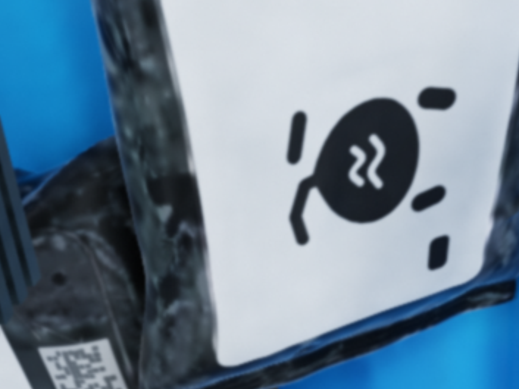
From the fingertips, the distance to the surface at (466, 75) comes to 4 centimeters.
